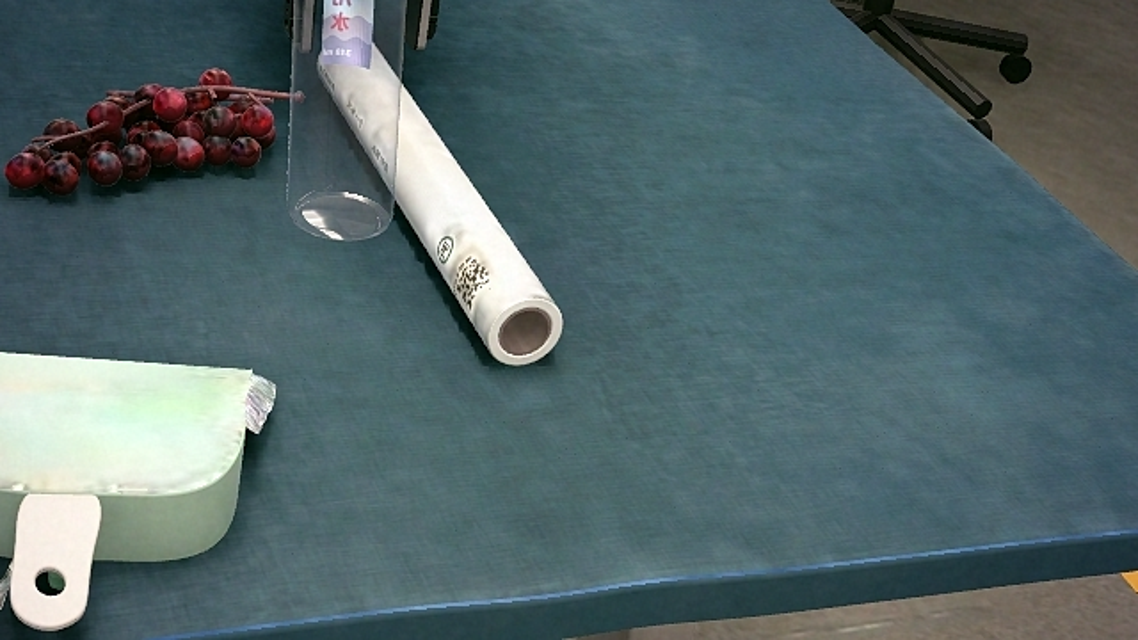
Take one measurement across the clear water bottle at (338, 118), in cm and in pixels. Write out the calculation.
Actual span: about 5.5 cm
Opposite edges: (290, 116), (398, 121)
Apparent span = sqrt((398 - 290)^2 + (121 - 116)^2) = 108 px
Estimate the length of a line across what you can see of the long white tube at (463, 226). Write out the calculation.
Actual span: about 3.9 cm
Opposite edges: (426, 251), (490, 209)
Apparent span = sqrt((490 - 426)^2 + (251 - 209)^2) = 77 px
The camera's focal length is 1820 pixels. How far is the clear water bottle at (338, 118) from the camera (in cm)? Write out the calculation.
Distance from the camera = focal length * actual span / apparent span = 1820 * 5.5 / 108 = 92.7 cm
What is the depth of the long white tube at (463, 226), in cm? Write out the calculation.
Distance from the camera = focal length * actual span / apparent span = 1820 * 3.9 / 77 = 92.2 cm
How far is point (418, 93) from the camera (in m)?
1.127
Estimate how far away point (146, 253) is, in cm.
91.8
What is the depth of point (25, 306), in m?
0.861
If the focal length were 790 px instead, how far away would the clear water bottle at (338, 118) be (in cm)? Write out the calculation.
Distance from the camera = focal length * actual span / apparent span = 790 * 5.5 / 108 = 40.2 cm
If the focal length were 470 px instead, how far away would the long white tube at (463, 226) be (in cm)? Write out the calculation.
Distance from the camera = focal length * actual span / apparent span = 470 * 3.9 / 77 = 23.8 cm
